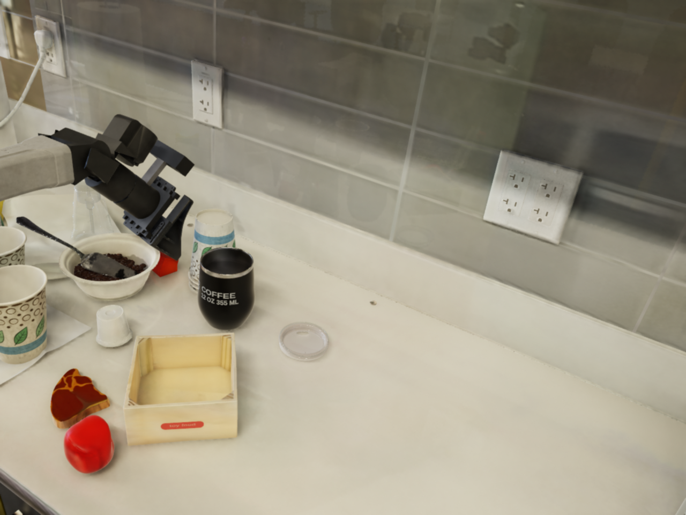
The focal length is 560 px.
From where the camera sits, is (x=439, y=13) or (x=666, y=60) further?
(x=439, y=13)

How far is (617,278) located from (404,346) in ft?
1.101

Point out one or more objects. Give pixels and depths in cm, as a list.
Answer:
- wooden box (187, 388): 77.6 cm
- red rounded toy (81, 450): 62.9 cm
- black tumbler (226, 285): 83.5 cm
- white bowl (98, 244): 98.0 cm
- toy steak (83, 397): 73.0 cm
- white napkin (57, 331): 84.2 cm

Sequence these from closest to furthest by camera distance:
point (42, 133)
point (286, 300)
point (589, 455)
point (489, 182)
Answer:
1. point (589, 455)
2. point (489, 182)
3. point (286, 300)
4. point (42, 133)

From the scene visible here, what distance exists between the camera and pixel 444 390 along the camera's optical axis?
84.0 centimetres

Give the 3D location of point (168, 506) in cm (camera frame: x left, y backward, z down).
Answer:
(19.5, -63.0, 27.8)

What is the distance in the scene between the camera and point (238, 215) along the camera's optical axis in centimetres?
113.8

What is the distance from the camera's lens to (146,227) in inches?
35.92

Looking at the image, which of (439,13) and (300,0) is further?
(300,0)

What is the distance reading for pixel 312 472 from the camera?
0.691m

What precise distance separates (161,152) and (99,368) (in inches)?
14.09

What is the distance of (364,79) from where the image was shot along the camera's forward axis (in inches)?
35.09

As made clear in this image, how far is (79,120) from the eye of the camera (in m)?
1.280

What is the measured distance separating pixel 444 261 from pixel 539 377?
23.8cm

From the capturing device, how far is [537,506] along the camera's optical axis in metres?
0.688

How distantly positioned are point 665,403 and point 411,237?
46.4cm

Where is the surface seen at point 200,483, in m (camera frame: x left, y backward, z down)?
(0.167, -0.659, 0.264)

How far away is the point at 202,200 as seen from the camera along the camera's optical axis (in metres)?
1.173
